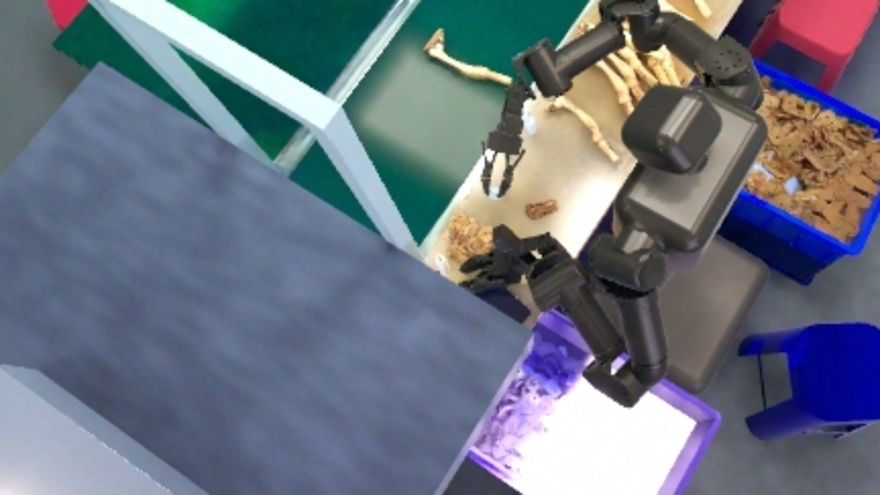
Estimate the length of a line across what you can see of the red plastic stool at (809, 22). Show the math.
Physical span ~ 27.9 cm
Edges: (776, 4), (856, 48)
Span in pixels = sqrt((856 - 776)**2 + (48 - 4)**2) = 91 px
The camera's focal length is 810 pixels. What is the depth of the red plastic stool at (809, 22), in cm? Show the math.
Distance from the camera = focal length * physical span / span in pixels = 810 * 27.9 / 91 = 248.3 cm
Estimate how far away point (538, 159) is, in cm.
206.8
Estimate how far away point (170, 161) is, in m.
1.774
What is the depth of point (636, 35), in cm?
188.2
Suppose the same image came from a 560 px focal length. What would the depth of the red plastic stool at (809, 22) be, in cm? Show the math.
Distance from the camera = focal length * physical span / span in pixels = 560 * 27.9 / 91 = 171.7 cm
